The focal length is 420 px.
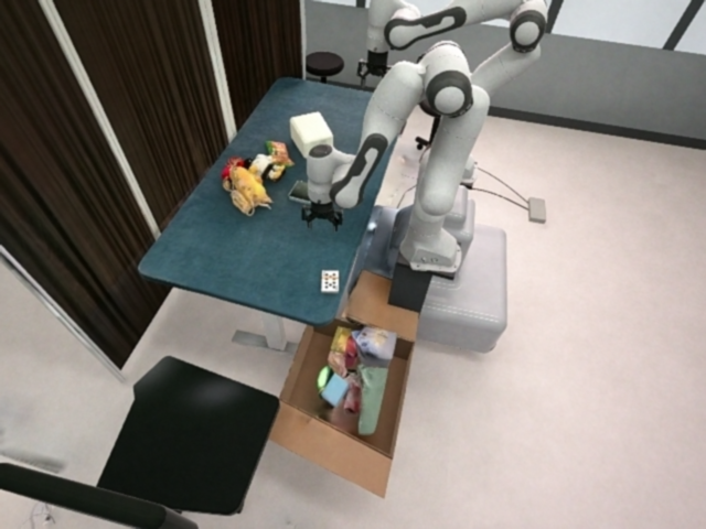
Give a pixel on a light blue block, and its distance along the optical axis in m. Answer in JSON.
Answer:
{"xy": [331, 392], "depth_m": 1.558}

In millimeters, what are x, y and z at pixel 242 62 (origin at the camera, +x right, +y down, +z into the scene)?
(-602, -1100, 2288)

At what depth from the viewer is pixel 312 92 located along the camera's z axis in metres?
2.20

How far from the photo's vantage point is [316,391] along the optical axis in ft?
5.67

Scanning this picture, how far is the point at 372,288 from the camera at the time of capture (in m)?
1.78

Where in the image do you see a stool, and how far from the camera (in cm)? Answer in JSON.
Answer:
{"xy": [325, 65], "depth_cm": 292.3}

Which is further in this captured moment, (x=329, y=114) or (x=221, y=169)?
(x=329, y=114)

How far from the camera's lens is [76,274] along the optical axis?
1552 mm

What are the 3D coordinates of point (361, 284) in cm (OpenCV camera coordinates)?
(3.5, 8.6, 178.5)

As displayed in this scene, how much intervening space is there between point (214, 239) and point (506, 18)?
1229mm

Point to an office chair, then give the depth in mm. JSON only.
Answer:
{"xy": [205, 430], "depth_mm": 1377}

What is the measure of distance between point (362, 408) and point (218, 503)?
1.812 feet

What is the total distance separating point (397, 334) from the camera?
171.3 centimetres

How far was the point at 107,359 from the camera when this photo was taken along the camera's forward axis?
1.81 metres

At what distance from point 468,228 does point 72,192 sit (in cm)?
145.8

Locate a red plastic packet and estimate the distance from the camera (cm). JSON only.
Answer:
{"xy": [352, 409], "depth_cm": 157.3}

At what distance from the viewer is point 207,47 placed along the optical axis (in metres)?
1.75

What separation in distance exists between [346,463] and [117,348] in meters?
1.18

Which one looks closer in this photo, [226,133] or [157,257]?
[157,257]

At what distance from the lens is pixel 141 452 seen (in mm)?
1328

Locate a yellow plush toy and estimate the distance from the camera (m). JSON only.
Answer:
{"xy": [253, 193], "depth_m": 1.618}
